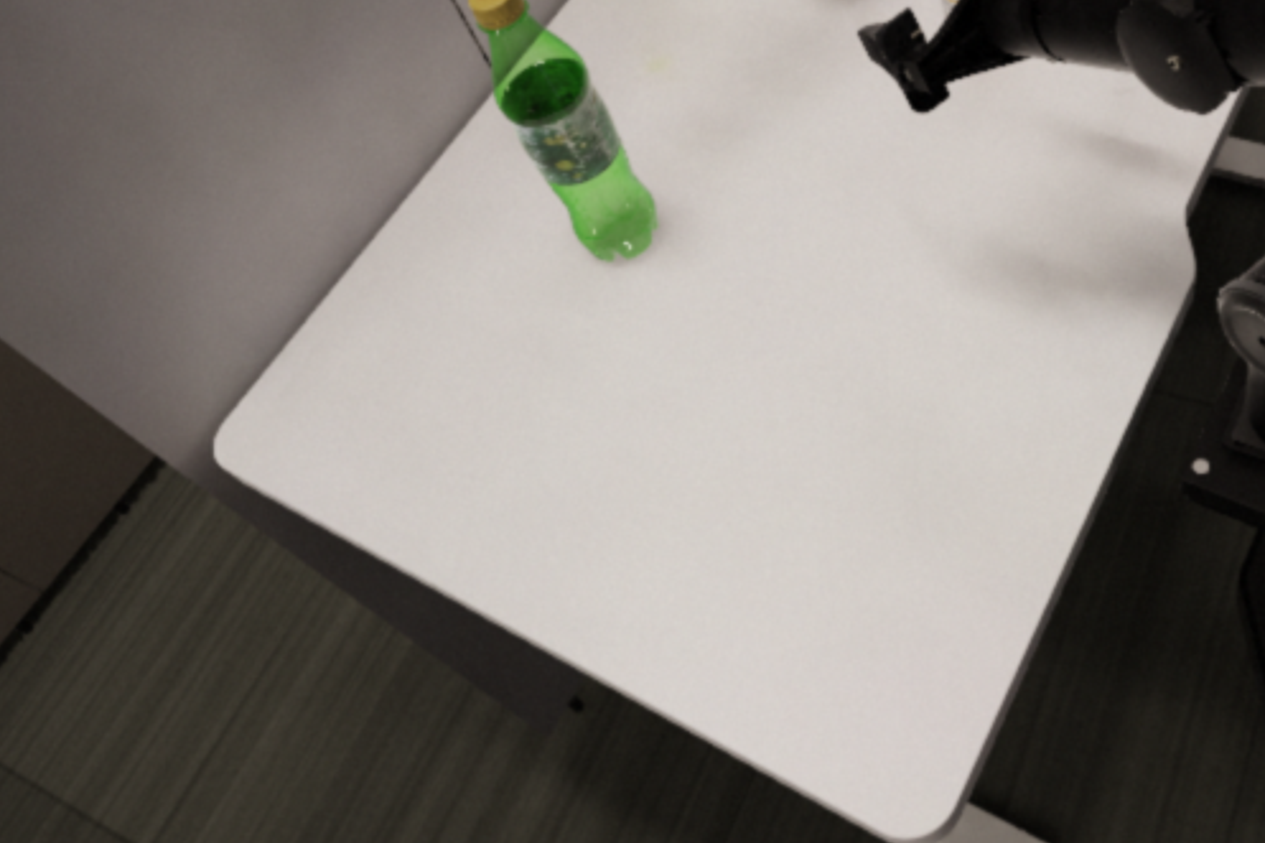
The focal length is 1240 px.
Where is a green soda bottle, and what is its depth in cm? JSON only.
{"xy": [543, 67], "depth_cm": 77.2}
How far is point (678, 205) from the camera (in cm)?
94.3
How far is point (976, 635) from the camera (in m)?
0.70
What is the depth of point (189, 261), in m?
0.86
